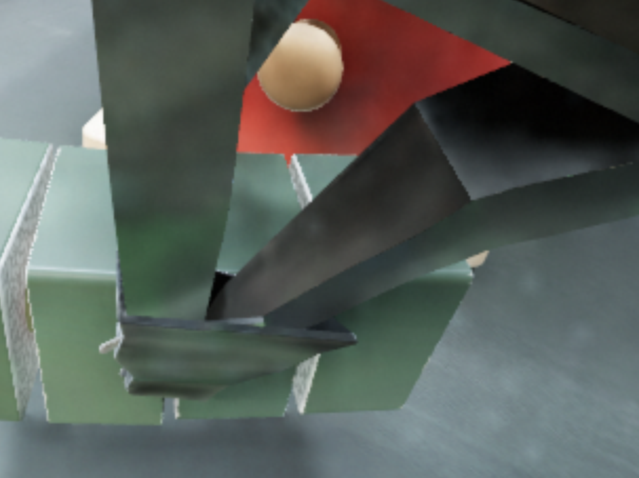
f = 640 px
How far is it from the spot at pixel 372,177 over to the spot at pixel 566,268? I need it in cm. Just the number. Answer: 19
When you look at this picture and think about how far things are from the camera, which would you say is nearer, the spot at pixel 24,45 or the spot at pixel 540,209? Answer: spot at pixel 540,209
does the spot at pixel 490,447 exceed 7.7 cm in distance from the camera
True or false? Answer: True.
Find which of the spot at pixel 422,434 and the spot at pixel 566,268 lies farther from the camera. Answer: spot at pixel 566,268
